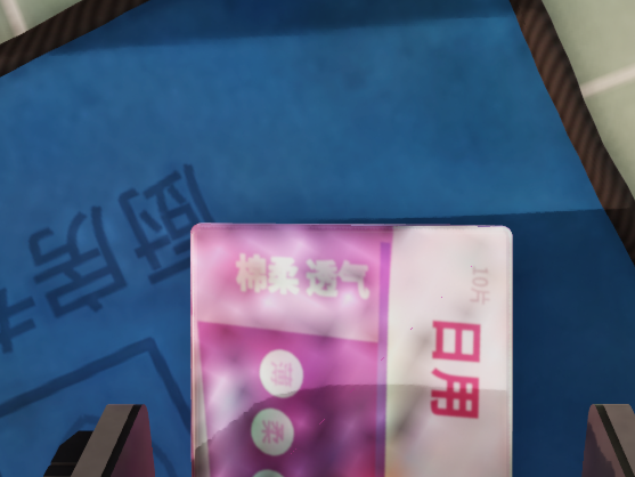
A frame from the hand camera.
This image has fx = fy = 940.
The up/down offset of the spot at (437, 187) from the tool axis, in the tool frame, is 3.2 centimeters up.
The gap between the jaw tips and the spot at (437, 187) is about 6.8 centimeters.
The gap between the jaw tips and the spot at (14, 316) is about 9.8 centimeters.
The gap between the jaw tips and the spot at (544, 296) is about 6.5 centimeters.
